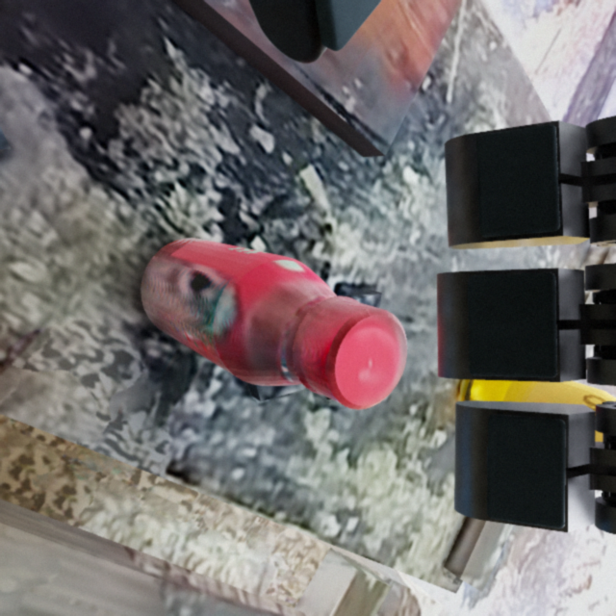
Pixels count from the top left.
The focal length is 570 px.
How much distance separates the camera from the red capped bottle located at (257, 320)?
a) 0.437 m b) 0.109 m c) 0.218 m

c) 0.218 m

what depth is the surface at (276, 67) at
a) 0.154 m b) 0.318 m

b) 0.318 m

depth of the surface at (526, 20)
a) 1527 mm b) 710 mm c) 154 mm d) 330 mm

a) 1527 mm

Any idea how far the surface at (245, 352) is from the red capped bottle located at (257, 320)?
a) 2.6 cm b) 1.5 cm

b) 1.5 cm

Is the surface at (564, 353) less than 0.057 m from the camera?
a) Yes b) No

b) No

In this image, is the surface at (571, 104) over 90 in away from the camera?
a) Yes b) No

b) No

